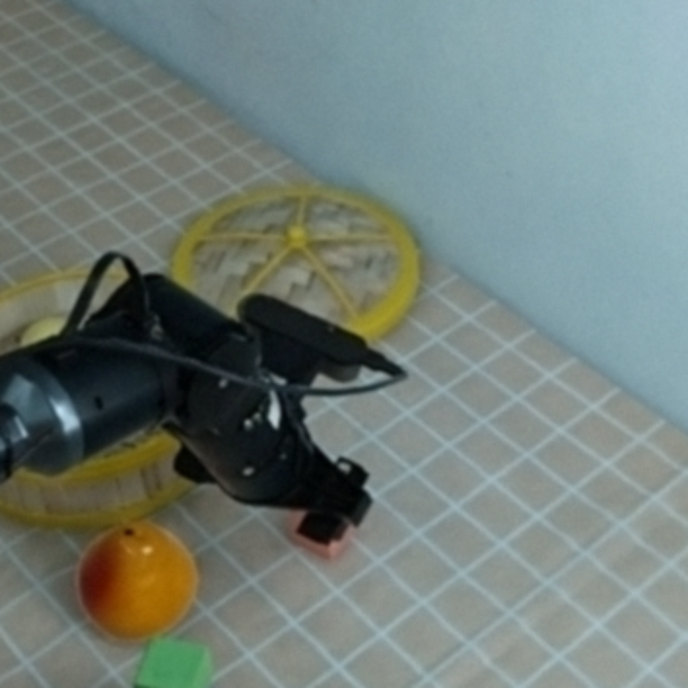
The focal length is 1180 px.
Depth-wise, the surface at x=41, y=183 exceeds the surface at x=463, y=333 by 0.169 m.
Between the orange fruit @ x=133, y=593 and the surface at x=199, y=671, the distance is 0.110 m.
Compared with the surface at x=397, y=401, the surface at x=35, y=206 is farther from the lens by 0.200 m.
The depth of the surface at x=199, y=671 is 0.663 m.
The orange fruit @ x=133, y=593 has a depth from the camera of 0.756 m.
